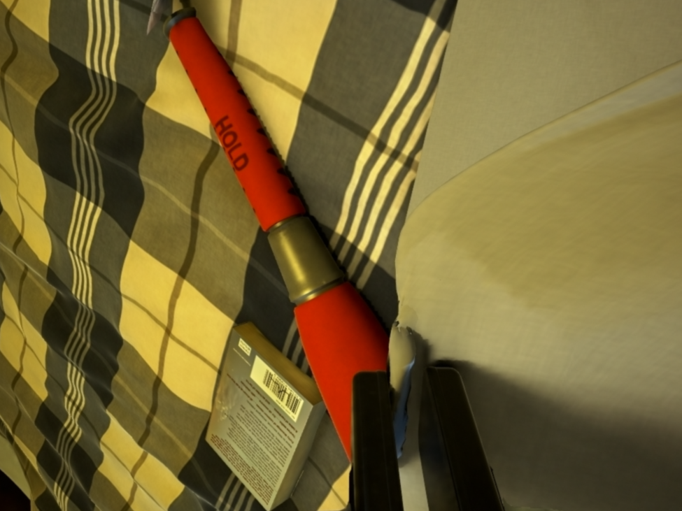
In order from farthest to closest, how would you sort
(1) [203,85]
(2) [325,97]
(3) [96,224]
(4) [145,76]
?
1. (3) [96,224]
2. (4) [145,76]
3. (1) [203,85]
4. (2) [325,97]

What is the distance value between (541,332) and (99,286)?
1.906 feet

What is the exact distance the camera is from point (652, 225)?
0.072 metres

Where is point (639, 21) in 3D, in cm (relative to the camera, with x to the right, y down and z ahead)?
(12.8, -10.1, 19.9)

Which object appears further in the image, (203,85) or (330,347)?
(203,85)

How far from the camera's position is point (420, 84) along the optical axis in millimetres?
273

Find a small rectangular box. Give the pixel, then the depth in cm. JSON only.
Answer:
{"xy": [288, 414], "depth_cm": 40.4}

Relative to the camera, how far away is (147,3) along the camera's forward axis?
38.4 cm

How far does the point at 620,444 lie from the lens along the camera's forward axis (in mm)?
89

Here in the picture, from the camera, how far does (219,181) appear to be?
0.397 meters

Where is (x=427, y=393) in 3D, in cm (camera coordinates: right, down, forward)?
(1.6, 2.5, 8.5)

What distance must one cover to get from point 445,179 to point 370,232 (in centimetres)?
7.2

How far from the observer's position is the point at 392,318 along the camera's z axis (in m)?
0.332

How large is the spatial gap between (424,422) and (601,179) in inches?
2.09

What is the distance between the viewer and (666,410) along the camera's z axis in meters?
0.083

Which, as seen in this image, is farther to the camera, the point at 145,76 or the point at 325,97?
the point at 145,76

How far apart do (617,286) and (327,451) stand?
0.392 meters

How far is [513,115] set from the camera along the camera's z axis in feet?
0.785

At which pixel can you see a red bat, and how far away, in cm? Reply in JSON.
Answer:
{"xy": [331, 330], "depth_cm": 31.8}
